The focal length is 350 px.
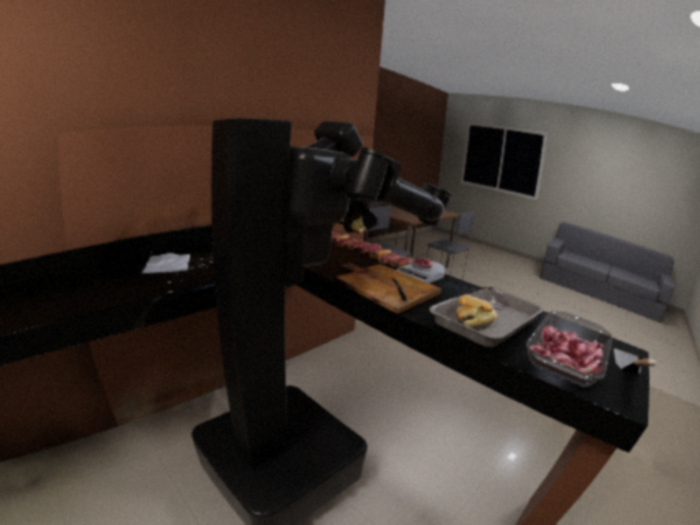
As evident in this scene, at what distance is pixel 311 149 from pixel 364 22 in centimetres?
171.1

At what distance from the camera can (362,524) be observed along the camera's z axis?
1.25 meters

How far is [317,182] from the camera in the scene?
0.94 metres

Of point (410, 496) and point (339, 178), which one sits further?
point (410, 496)

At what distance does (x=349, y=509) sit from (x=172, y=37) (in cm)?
233.3

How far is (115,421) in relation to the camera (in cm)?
152.4

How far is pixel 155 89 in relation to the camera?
1265 mm

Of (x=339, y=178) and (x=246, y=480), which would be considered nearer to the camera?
(x=339, y=178)

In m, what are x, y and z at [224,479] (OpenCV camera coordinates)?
(-0.487, 0.843, 1.108)

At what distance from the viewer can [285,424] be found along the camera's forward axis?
1237mm

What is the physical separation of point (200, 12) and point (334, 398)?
7.578 ft

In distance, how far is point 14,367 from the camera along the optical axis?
1.05m

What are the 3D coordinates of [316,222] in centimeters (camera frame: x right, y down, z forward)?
(-9.8, -11.9, 101.3)

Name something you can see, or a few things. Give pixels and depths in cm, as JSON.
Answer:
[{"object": "brown wooden cutting board", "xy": [373, 287], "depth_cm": 131.9}, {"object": "white cloth", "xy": [153, 263], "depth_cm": 138.7}, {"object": "metal spatula", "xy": [624, 357], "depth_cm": 92.6}, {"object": "silver foil tray", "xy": [446, 313], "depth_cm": 117.7}, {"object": "white kitchen scale", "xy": [417, 274], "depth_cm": 148.8}, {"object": "clear rectangular tray", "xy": [598, 332], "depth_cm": 102.3}]

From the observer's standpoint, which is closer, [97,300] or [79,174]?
[97,300]

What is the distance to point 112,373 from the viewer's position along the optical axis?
1472mm

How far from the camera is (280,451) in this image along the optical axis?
4.168ft

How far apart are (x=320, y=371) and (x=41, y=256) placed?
1.87m
